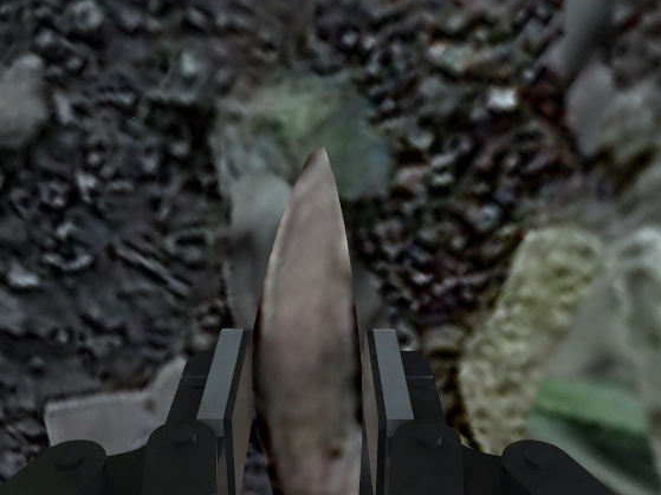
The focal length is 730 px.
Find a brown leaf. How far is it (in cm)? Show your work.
Position in the image: (290, 321)
Edge pixels: (255, 320), (356, 320)
Span in the image = 356 − 255 = 101 px
Real span ≈ 2.4 cm
Depth = focal length × real span / span in the image = 730 × 2.4 / 101 = 17.3 cm
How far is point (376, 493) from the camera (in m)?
0.143
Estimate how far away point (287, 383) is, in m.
0.173
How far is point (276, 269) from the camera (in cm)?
16.1
